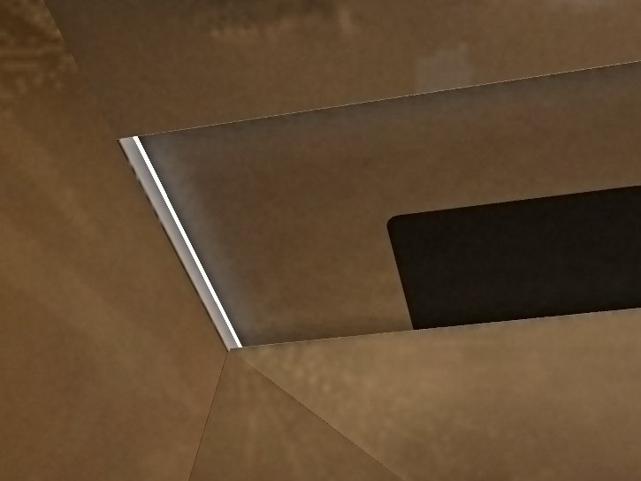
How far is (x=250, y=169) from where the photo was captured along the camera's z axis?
23.0 centimetres

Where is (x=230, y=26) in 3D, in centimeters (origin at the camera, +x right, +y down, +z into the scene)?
(-2.5, -6.0, 18.8)

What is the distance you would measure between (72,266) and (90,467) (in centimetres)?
5.4

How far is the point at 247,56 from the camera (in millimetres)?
193

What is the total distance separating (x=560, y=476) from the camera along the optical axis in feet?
0.670

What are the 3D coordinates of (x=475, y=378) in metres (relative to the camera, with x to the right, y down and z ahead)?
(0.056, 0.050, 0.239)

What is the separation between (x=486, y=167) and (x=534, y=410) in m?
0.083

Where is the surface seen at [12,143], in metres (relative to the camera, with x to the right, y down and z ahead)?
(-0.075, -0.024, 0.174)

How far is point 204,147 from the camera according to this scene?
0.227 meters

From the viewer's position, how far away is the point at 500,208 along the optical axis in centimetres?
22.8

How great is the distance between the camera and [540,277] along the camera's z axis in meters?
0.246

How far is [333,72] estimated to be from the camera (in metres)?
0.193

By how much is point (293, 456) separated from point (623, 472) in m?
0.108

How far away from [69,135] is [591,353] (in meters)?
0.185

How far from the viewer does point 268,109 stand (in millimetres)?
204

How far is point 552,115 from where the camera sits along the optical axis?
201 millimetres

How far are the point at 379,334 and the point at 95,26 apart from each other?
5.92 inches

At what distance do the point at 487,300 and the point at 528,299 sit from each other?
0.62 inches
